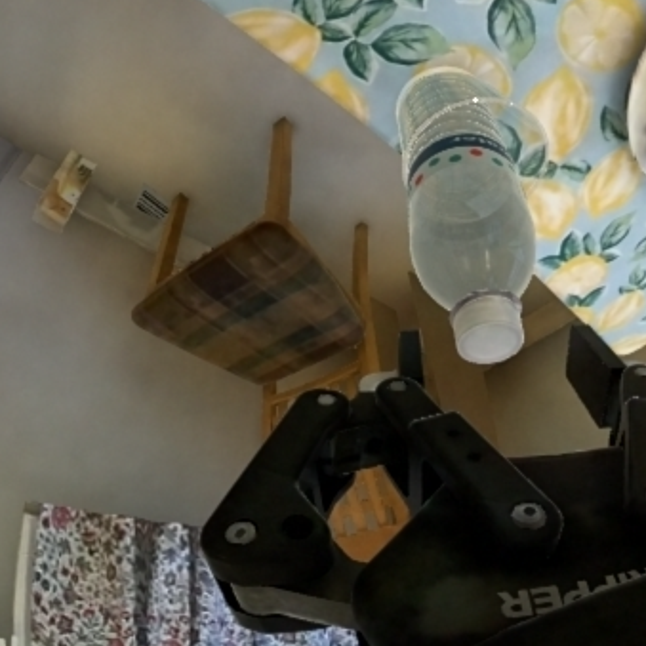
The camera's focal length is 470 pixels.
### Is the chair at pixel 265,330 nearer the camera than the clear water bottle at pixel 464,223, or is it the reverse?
clear water bottle

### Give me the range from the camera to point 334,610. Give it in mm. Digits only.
73

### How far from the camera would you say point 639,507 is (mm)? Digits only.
64

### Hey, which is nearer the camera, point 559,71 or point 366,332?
point 559,71

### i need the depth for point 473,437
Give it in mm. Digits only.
91

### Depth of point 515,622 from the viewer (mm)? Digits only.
56

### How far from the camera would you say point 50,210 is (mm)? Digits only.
1019

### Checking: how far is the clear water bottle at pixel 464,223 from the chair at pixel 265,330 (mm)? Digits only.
860

